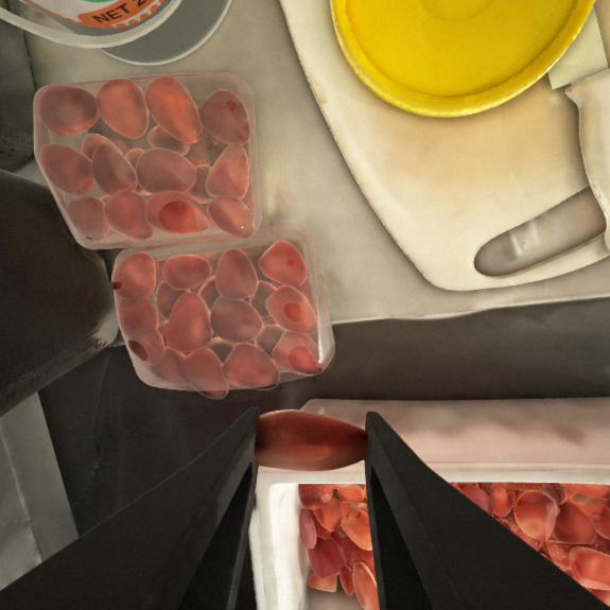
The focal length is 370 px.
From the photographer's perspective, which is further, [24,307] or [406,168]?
[406,168]

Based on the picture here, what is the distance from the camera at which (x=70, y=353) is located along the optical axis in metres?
0.264

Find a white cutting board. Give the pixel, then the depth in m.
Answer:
(516, 145), 0.252 m

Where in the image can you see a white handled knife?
[595, 80]

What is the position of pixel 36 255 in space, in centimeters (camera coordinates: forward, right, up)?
(24.4, -17.4, 3.3)

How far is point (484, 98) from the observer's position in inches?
9.28

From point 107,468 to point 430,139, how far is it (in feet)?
1.307

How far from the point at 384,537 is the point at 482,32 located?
0.287 meters

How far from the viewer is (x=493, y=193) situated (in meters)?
0.261

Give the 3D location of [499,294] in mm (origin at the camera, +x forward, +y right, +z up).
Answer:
(284, 151, 9)

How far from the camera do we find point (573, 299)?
27.8 cm

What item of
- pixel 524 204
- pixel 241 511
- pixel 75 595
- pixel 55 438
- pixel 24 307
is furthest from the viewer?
pixel 55 438

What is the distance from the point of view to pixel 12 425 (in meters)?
0.365

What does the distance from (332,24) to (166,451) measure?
370 mm

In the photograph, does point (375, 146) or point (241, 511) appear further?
point (375, 146)

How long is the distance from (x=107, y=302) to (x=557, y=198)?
1.154 ft

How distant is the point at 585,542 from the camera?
254mm

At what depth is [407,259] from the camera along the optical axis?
0.286 metres

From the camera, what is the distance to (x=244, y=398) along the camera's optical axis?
1.068 feet

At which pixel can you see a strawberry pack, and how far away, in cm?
(190, 185), 24.2 cm
